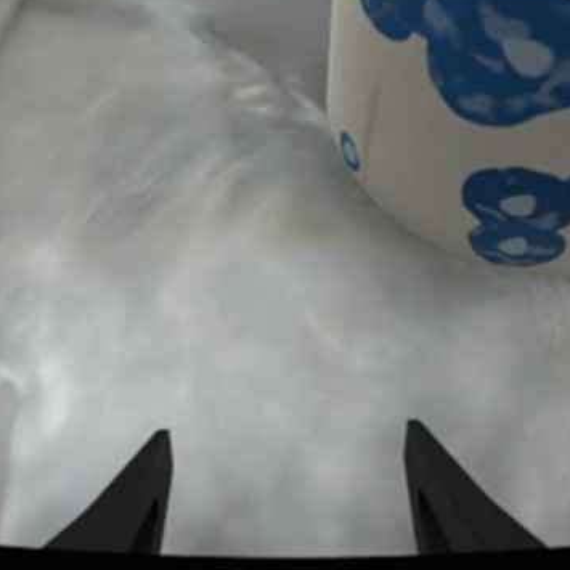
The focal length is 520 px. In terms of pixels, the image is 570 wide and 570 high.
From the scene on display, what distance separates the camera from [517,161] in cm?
16.5

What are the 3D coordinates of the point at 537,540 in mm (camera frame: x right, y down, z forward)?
(41, 39, 95)

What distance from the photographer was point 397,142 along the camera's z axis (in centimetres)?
19.7

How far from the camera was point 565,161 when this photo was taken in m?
0.157

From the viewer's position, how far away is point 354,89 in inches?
8.03

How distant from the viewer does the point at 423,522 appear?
0.128 metres

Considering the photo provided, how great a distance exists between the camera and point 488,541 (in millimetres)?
94

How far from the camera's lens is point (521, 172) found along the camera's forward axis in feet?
0.556

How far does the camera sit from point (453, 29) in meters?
0.137

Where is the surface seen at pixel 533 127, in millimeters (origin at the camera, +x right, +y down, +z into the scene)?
(75, -50, 150)

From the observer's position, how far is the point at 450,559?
0.66 inches
